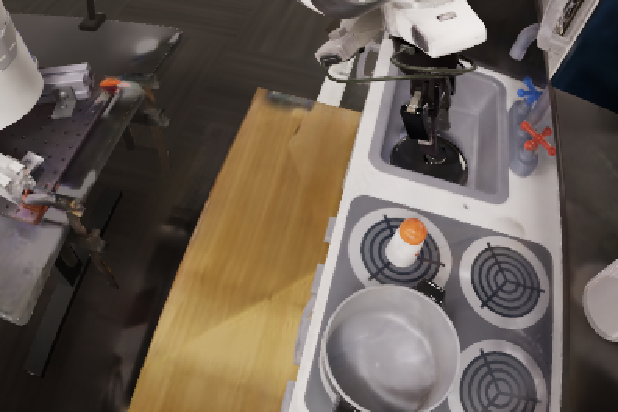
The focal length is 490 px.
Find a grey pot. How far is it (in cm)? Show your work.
Pixel: (406, 372)
Endpoints: (320, 369), (458, 338)
Span in pixels = √((458 - 320)² + (369 - 338)²) = 141 px
True span ≈ 12.9 cm
Depth = focal length × true span / span in pixels = 490 × 12.9 / 141 = 44.8 cm
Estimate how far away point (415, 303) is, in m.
0.459
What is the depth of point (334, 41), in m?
0.504
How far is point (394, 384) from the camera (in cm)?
46.1
